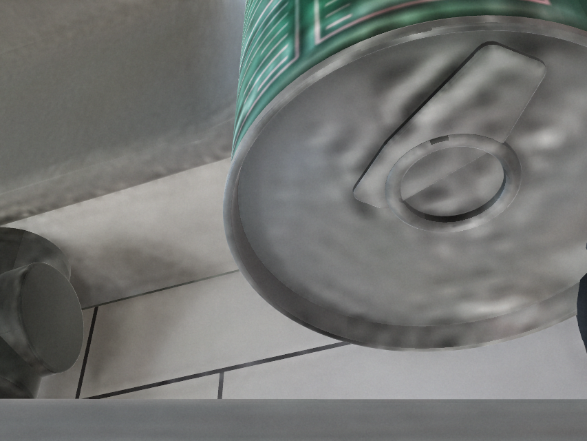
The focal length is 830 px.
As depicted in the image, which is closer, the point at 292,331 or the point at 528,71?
the point at 528,71

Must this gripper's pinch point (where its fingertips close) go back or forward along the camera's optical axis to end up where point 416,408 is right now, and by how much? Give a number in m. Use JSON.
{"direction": "back", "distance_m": 0.054}

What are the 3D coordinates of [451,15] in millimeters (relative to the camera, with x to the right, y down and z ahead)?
(19, -25, 100)

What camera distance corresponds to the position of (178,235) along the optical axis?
0.823 feet

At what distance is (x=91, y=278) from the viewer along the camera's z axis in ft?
0.872

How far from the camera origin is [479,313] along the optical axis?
14.5 centimetres

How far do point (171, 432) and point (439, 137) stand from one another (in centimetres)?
7.5

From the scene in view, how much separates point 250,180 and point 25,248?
145 mm

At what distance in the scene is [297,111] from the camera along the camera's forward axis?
4.41 inches

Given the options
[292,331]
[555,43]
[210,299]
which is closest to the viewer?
[555,43]

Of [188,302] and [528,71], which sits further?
[188,302]

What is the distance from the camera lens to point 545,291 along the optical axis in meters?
0.141

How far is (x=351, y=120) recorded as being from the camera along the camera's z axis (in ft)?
0.372

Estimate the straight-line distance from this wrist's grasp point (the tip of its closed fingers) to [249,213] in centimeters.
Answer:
2.2

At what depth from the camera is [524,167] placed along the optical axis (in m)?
0.120

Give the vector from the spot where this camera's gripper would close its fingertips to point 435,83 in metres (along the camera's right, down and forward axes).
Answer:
(0.020, -0.023, 0.004)

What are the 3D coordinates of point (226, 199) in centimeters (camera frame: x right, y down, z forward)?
(-1.0, -0.3, 11.8)

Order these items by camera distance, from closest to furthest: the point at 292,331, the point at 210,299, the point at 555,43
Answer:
the point at 555,43
the point at 292,331
the point at 210,299

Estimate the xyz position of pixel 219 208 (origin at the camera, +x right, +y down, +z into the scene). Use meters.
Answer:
(-0.022, -0.004, 0.242)

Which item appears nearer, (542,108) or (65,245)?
(542,108)

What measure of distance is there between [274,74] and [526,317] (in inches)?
2.51

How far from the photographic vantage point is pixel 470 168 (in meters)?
0.120

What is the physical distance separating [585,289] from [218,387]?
14.8cm

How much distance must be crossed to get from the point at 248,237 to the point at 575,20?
0.187ft

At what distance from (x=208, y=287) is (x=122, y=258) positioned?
1.12 inches

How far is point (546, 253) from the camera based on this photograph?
13.4 cm

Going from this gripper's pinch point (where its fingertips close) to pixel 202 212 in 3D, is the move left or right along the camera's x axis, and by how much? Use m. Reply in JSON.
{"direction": "left", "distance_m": 0.025}
